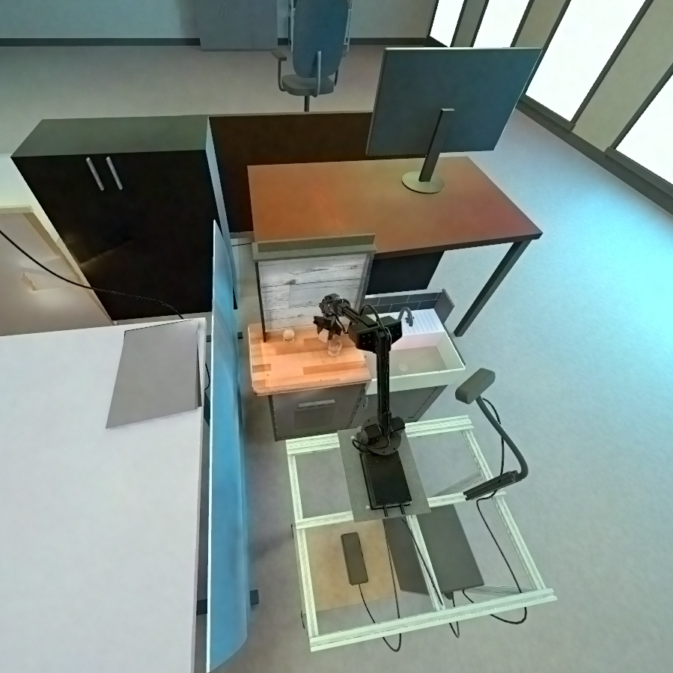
what is distance of the surface at <258, 528> to the camera
[m] Round it. Return JSON.
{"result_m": 1.22}
Where along the depth axis is the surface at <276, 379>, counting from the camera in m? Round it. Return JSON.
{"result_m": 1.03}
Camera-to-surface at <577, 603> range in m? Round it. Return JSON.
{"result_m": 1.27}
How far is the surface at <324, 570> from where the picture was taken in m? Round it. Return JSON.
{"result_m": 1.05}
